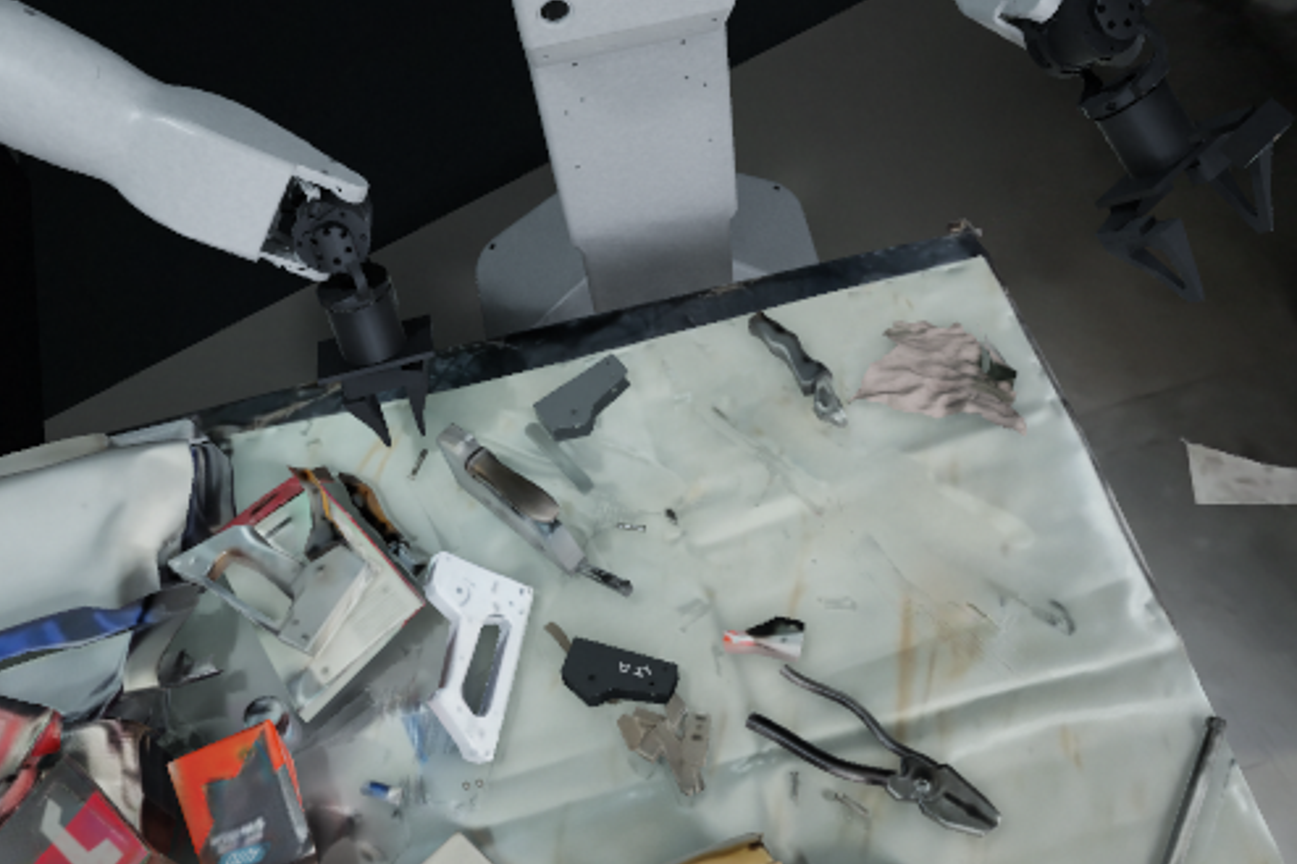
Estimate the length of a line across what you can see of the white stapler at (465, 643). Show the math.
Actual size ≈ 14.0 cm
Opposite edges: (446, 728), (484, 567)
Size in the image = √((484 - 446)² + (728 - 567)²) = 165 px
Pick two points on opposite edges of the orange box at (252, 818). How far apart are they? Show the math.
Actual size ≈ 8.7 cm
Opposite edges: (191, 839), (301, 803)
Size in the image = √((301 - 191)² + (839 - 803)²) = 116 px
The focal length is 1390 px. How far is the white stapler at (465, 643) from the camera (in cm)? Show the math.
Depth = focal length · actual size / size in the image = 1390 · 14.0 / 165 = 117.9 cm
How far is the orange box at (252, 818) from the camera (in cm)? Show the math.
Depth = focal length · actual size / size in the image = 1390 · 8.7 / 116 = 104.2 cm
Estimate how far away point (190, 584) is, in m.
1.201
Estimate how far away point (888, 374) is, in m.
1.309
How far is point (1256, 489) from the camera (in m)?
2.113
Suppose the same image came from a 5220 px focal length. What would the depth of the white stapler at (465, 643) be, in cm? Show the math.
Depth = focal length · actual size / size in the image = 5220 · 14.0 / 165 = 442.9 cm
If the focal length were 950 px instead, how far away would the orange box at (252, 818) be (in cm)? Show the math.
Depth = focal length · actual size / size in the image = 950 · 8.7 / 116 = 71.2 cm
